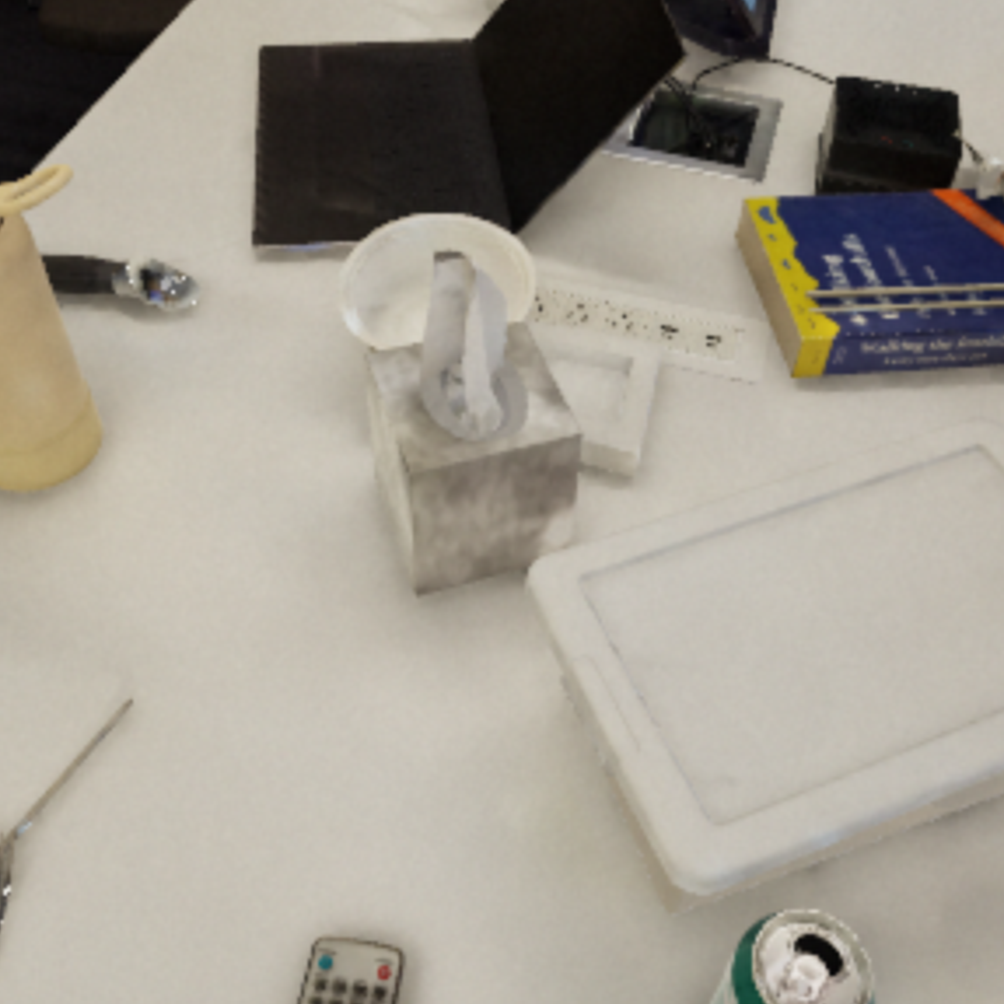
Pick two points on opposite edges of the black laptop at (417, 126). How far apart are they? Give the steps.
Real size ≈ 40.8 cm
Endpoints: (252, 206), (668, 5)
Size in pixels = √((668 − 252)² + (206 − 5)²) = 462 px
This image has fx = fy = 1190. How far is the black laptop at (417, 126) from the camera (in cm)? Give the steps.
Distance from the camera = focal length × real size ÷ size in pixels = 1190 × 40.8 ÷ 462 = 105.1 cm
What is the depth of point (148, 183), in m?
1.111
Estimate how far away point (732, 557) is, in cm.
68.1
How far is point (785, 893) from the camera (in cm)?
67.6
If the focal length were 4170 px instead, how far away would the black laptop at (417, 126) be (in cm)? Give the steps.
Distance from the camera = focal length × real size ÷ size in pixels = 4170 × 40.8 ÷ 462 = 368.3 cm
